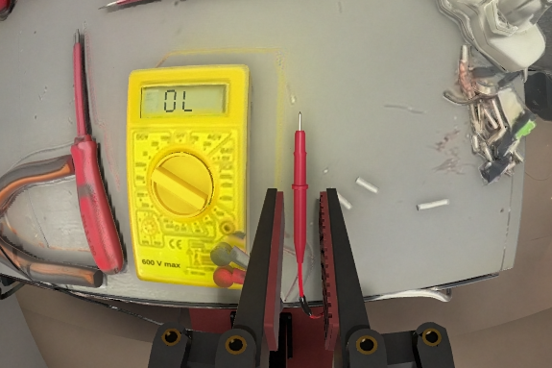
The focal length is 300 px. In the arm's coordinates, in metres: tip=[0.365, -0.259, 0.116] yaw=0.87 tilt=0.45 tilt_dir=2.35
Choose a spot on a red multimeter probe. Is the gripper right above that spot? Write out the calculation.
Red multimeter probe: pixel (300, 192)
Going straight down, the gripper lands at: (299, 198)
Error right in the picture ≈ 0.000 m
Error up in the picture ≈ 0.003 m
Picture right, in the arm's axes = (cos(yaw), sin(yaw)) = (cos(0.87), sin(0.87)) = (0.645, 0.764)
Picture up, in the arm's axes = (-sin(yaw), cos(yaw)) = (-0.764, 0.645)
Move = error right * picture right + error up * picture up = 0.000 * (0.645, 0.764) + 0.003 * (-0.764, 0.645) = (-0.002, 0.002) m
Target = tip + move = (0.365, -0.259) + (-0.002, 0.002) = (0.363, -0.257) m
Distance to move = sqrt((-0.002)^2 + 0.002^2) = 0.003 m
Lined up (within 0.02 m)? 0.003 < 0.02, so yes
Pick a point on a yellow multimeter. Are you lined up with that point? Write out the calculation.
Yellow multimeter: pixel (207, 174)
Going straight down, the gripper lands at: (299, 198)
Error right in the picture ≈ -0.049 m
Error up in the picture ≈ 0.016 m
Picture right, in the arm's axes = (cos(yaw), sin(yaw)) = (cos(0.87), sin(0.87)) = (0.645, 0.764)
Picture up, in the arm's axes = (-sin(yaw), cos(yaw)) = (-0.764, 0.645)
Move = error right * picture right + error up * picture up = -0.049 * (0.645, 0.764) + 0.016 * (-0.764, 0.645) = (-0.044, -0.027) m
Target = tip + move = (0.365, -0.259) + (-0.044, -0.027) = (0.321, -0.286) m
Distance to move = sqrt((-0.044)^2 + (-0.027)^2) = 0.052 m
Lined up (within 0.02 m)? 0.052 >= 0.02, so no
